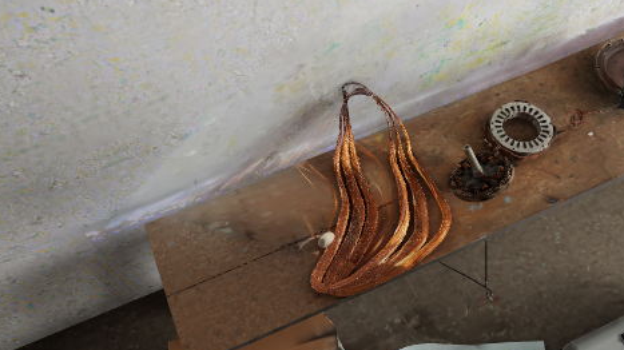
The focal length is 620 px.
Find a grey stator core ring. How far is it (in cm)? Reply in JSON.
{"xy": [496, 142], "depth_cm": 143.5}
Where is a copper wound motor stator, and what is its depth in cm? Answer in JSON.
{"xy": [475, 172], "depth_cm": 135.5}
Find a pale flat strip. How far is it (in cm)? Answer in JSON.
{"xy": [531, 346], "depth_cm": 166.3}
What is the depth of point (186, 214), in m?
1.446
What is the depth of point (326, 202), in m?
1.423
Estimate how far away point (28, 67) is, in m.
1.068
